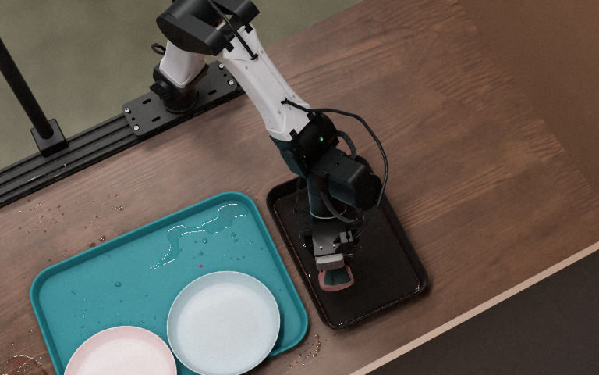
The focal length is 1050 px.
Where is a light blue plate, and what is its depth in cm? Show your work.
Position in the image: (203, 339)
Opposite edges: (166, 323), (280, 323)
Apparent size = 280 - 166 = 114 px
Actual size ≈ 18.4 cm
Depth = focal length · actual size / apparent size = 1050 · 18.4 / 114 = 169.5 cm
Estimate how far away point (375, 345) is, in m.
1.695
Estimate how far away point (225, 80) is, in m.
1.857
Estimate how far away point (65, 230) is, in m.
1.797
